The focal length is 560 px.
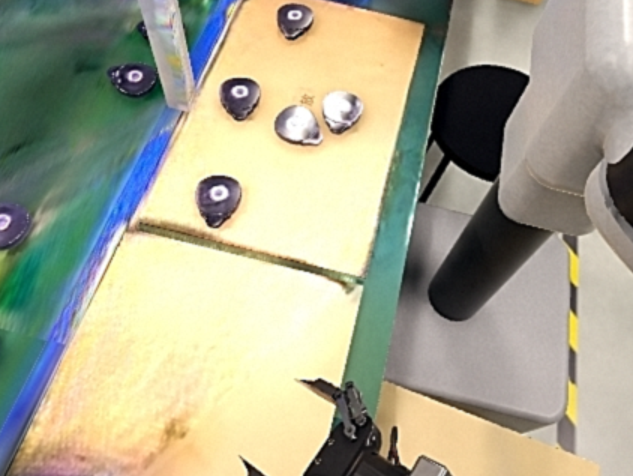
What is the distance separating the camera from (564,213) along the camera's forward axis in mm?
749

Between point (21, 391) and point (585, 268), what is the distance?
5.031 feet

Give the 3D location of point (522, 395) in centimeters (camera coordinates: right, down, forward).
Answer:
(46.1, 34.9, 125.7)

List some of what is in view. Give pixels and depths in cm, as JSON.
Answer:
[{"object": "tan board", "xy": [290, 192], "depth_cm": 88.1}, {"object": "grey metal post", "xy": [179, 87], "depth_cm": 87.8}]

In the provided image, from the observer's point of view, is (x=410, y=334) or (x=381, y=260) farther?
(x=410, y=334)

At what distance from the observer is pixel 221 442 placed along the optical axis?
726mm

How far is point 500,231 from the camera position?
92.5cm

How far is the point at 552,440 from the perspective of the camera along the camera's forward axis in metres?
1.475

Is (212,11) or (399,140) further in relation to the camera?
(212,11)

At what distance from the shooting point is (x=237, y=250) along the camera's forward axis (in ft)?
2.754

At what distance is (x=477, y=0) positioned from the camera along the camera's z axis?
7.125 feet

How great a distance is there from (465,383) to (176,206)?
774mm

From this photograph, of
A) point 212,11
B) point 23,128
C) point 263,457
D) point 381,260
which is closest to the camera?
point 263,457

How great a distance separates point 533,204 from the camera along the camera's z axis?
0.749 metres

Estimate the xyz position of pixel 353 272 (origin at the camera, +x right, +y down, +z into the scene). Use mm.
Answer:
(55, 50, 830)

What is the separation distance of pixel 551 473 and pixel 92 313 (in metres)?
0.823

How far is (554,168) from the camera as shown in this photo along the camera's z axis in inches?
23.92

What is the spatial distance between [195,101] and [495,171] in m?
0.717
